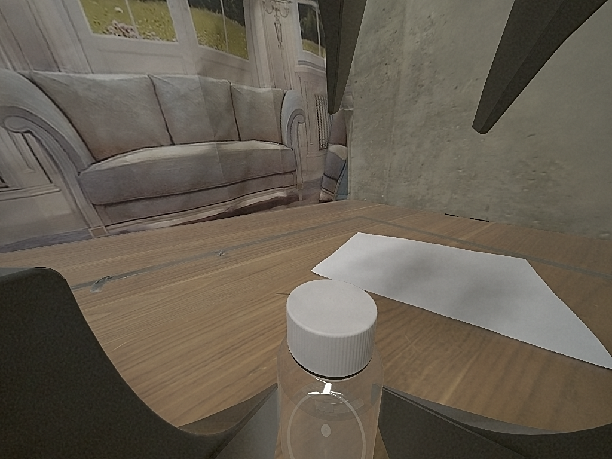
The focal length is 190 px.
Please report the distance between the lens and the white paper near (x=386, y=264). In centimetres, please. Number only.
31.0
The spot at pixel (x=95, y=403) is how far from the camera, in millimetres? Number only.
15
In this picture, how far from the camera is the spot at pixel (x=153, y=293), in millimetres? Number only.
257
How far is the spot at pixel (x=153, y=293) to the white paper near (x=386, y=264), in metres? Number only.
0.340
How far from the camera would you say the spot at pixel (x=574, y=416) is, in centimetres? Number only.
12.3
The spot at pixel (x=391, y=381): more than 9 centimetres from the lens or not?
Yes
